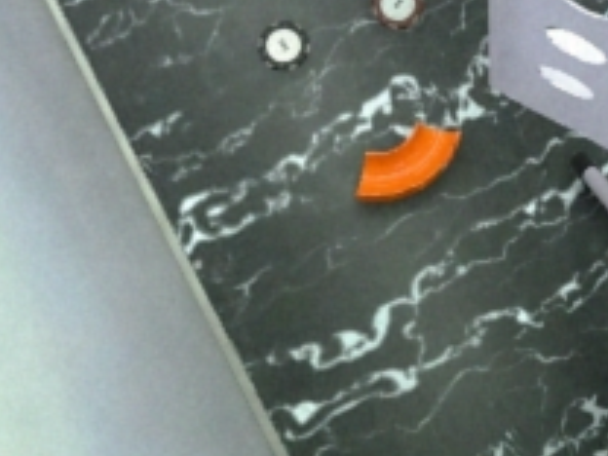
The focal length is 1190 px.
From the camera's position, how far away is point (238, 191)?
901 mm

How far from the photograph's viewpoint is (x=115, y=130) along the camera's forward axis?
952 millimetres

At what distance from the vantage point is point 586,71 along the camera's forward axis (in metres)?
0.361

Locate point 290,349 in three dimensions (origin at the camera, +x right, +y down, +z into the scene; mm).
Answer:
(-9, 89, 876)

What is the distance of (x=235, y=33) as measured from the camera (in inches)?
36.30

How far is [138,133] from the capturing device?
0.917 m

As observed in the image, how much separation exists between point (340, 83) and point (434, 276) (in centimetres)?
16.5

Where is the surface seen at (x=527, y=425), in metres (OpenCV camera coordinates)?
(0.161, 0.143, 0.847)

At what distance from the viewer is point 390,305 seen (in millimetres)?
873

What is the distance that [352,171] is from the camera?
2.931ft

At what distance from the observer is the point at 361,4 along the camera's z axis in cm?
91.5

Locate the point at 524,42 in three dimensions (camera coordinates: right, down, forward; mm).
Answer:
(69, -58, 368)

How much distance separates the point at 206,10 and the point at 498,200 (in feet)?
0.887

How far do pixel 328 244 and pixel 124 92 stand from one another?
198 millimetres

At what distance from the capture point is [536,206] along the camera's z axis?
87.3 centimetres
